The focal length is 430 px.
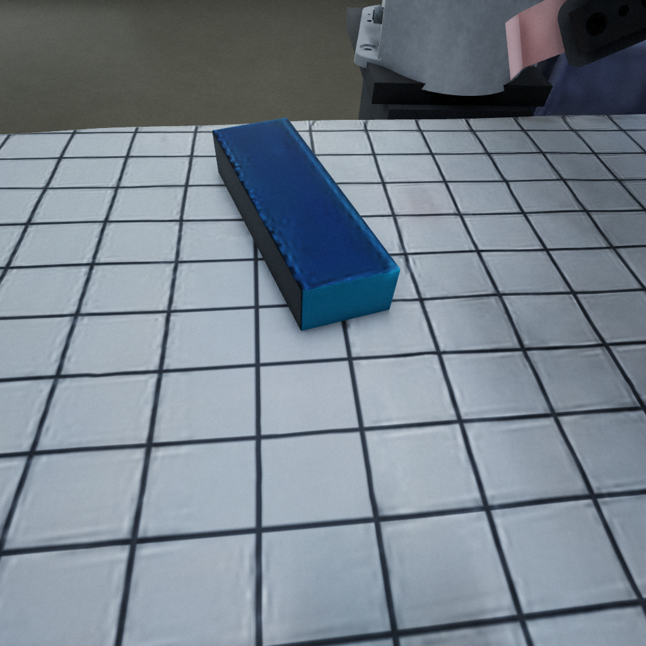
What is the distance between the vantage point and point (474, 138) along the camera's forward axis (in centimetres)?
36.6

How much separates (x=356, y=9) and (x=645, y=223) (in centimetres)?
41.1

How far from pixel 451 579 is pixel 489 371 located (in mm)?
98

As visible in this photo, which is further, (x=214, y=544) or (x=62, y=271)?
(x=62, y=271)

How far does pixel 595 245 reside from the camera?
0.29m

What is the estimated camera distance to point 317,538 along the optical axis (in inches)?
6.63

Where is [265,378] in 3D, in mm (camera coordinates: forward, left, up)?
(211, 28, -27)

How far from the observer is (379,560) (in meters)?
0.17

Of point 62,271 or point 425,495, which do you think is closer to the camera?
point 425,495

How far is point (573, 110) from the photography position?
554mm

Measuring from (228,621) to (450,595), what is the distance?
0.263 ft

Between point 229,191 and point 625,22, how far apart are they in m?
0.22

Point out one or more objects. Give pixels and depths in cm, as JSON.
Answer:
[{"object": "blue box", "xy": [327, 308], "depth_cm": 22.1}]

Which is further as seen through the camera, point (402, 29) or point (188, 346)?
point (402, 29)

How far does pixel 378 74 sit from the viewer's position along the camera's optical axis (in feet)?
1.32

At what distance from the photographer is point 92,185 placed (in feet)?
0.98

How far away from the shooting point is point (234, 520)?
0.17 meters

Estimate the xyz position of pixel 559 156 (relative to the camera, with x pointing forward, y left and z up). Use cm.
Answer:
(35.5, -19.4, 13.7)
